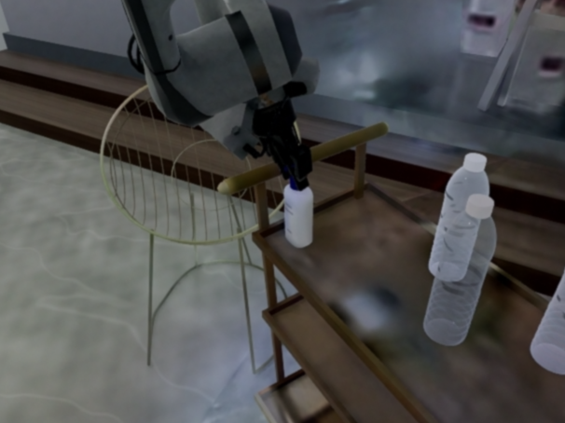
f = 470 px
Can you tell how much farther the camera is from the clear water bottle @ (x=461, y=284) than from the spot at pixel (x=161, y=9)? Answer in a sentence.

I'd say 21.2 cm.

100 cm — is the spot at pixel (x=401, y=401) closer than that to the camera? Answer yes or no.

yes

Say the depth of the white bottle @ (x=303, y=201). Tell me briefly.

Approximately 80.5 cm.

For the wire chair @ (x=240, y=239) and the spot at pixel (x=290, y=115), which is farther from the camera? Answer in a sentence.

The more distant is the wire chair @ (x=240, y=239).

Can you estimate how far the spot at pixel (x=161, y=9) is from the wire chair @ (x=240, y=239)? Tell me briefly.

Just about 93.3 cm.

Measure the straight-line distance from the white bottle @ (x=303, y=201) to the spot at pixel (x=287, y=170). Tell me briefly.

Best guess: 6.5 cm.

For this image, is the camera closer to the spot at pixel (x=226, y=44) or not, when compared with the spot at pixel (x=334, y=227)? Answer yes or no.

yes

